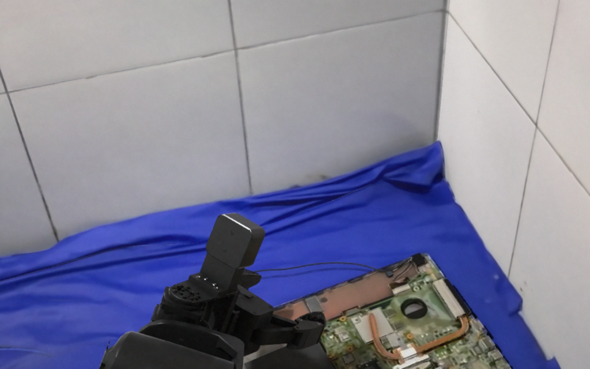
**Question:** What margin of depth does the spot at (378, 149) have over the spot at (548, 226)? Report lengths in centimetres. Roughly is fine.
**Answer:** The spot at (378, 149) sits deeper in the scene than the spot at (548, 226), by 29 centimeters.

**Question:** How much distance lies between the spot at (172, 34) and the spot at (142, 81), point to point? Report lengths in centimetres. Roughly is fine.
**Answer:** The spot at (172, 34) and the spot at (142, 81) are 8 centimeters apart.

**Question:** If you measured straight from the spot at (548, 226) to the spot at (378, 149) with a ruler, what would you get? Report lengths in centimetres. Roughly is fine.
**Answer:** From the spot at (548, 226) to the spot at (378, 149) it is 36 centimeters.

